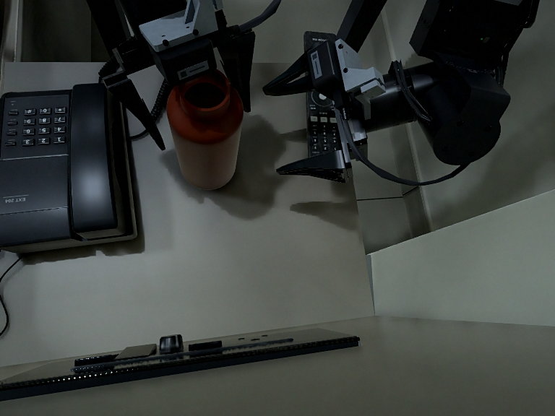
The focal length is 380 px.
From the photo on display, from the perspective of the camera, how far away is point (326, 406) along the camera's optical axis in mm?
129

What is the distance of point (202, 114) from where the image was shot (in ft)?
1.086

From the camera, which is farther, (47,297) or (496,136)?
(47,297)

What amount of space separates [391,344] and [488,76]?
25.3 centimetres

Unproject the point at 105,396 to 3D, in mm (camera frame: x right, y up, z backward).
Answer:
(-85, -94, -189)

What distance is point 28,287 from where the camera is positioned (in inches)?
17.37

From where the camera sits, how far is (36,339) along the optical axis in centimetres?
42.9

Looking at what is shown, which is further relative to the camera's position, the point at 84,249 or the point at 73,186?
the point at 84,249

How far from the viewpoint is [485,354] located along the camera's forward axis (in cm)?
17.9

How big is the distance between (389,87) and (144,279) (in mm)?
355

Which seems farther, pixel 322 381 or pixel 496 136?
pixel 496 136

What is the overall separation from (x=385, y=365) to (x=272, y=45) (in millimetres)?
974

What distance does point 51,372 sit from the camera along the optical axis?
24.3cm

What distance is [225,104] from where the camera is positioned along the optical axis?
0.333 m

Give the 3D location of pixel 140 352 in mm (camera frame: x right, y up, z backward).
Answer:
(-96, -101, -267)

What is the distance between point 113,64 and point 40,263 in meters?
0.273

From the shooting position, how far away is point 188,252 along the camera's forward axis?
0.479 meters

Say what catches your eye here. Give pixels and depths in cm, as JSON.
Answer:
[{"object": "black wall switch panel", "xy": [219, 356], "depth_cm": 23.6}, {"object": "wall switch panel rocker", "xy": [136, 354], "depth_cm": 26.3}, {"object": "red water bottle", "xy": [212, 151], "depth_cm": 37.5}, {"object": "telephone handset", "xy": [91, 211], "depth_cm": 40.5}]
